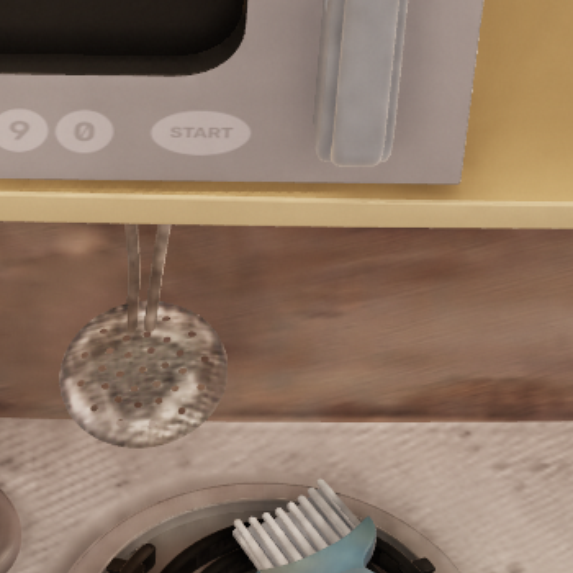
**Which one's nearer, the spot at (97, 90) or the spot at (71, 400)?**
The spot at (97, 90).

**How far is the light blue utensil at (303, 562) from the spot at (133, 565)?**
0.05 m.

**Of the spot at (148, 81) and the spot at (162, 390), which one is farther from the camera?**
The spot at (162, 390).

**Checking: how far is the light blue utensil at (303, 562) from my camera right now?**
1.30 m.

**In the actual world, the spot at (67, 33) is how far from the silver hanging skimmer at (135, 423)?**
0.24 m.

